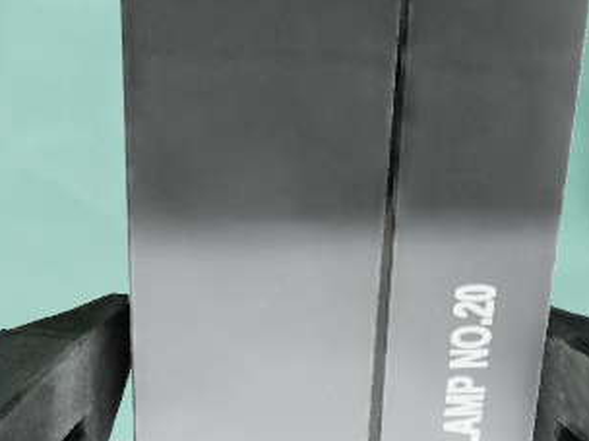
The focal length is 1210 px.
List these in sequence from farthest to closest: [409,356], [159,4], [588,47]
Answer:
1. [588,47]
2. [409,356]
3. [159,4]

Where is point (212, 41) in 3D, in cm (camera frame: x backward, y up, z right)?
(-13.0, 1.9, -0.9)

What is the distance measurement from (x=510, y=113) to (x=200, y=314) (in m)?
0.043

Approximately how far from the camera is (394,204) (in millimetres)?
142

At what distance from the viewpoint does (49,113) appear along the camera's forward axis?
0.454 meters

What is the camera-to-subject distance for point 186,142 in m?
0.135

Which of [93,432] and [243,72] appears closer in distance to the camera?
[243,72]

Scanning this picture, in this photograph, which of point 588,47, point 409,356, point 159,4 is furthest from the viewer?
point 588,47

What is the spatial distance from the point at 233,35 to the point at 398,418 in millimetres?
55

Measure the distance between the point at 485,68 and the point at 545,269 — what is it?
28mm

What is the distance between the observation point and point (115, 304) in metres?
0.166

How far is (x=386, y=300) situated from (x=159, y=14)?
0.045m

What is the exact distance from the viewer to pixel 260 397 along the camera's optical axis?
0.151 m

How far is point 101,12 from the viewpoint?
436mm

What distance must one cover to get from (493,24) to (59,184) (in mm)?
354

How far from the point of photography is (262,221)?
140 millimetres

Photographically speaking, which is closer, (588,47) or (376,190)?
(376,190)

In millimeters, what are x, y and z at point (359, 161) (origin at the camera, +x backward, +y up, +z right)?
(-138, 7, 7)

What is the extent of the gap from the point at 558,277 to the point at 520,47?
377 millimetres

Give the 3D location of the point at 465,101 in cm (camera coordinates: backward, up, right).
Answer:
(-13.7, 1.3, 1.9)

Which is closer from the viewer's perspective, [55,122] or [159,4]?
[159,4]

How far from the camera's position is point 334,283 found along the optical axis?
0.145 meters

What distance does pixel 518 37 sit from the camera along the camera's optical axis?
0.439 ft
